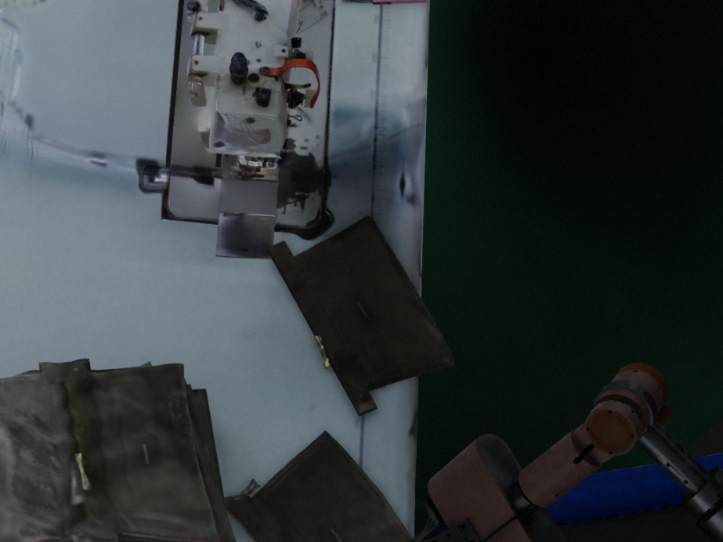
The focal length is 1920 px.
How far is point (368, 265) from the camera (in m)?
2.16
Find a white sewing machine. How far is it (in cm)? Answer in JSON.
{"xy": [238, 99], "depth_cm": 198.4}
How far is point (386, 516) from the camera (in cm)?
206.0
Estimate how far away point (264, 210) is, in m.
2.18
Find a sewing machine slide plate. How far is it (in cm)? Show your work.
Location: (231, 236)
Opposite edges: (217, 234), (274, 237)
Span in pixels = sqrt((274 - 217)**2 + (237 - 234)**2) = 57 px
True span ~ 6.4 cm
Distance = focal length * true span / span in pixels = 1920 * 6.4 / 57 = 215.6 cm
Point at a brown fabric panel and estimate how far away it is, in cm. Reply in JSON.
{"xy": [353, 534], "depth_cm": 205.0}
